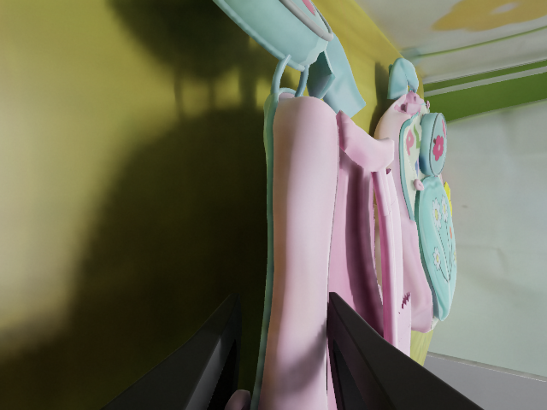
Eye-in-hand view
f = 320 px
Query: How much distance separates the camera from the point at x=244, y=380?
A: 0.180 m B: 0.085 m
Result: A
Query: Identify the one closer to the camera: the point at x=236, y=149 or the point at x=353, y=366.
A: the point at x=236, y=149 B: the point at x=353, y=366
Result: B
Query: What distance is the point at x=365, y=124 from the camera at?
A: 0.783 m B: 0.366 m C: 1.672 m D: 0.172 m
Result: B
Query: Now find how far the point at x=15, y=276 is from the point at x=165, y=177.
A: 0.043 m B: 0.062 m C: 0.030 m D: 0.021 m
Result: B
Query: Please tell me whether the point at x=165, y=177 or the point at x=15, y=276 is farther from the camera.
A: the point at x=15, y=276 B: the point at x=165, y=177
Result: B
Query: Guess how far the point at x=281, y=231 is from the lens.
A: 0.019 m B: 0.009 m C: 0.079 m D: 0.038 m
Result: C
